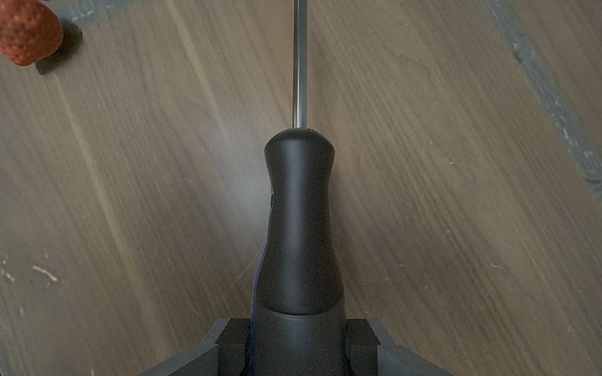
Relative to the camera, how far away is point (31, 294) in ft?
0.479

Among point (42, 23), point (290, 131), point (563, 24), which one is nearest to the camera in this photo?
point (290, 131)

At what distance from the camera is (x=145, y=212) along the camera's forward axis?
0.151 metres

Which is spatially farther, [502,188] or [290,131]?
[502,188]

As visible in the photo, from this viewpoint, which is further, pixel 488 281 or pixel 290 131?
pixel 488 281

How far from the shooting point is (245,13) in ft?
0.537

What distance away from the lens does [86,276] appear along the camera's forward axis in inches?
5.79

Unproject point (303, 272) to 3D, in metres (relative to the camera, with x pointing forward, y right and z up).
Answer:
(0.060, 0.001, -0.026)

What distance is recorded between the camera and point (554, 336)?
0.469ft

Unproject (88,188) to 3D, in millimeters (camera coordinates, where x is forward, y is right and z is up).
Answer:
(152, -164, 0)

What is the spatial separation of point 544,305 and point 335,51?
25.0 cm

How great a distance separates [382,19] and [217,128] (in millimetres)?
163

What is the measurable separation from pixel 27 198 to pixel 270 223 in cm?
21.7

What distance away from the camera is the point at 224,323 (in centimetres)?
7.2

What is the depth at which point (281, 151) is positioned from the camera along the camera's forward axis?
0.068 metres

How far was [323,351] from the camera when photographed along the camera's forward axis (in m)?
0.057

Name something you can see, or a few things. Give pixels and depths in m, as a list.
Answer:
- screwdriver [297,259]: 0.062 m

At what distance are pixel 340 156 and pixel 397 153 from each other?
0.145 ft
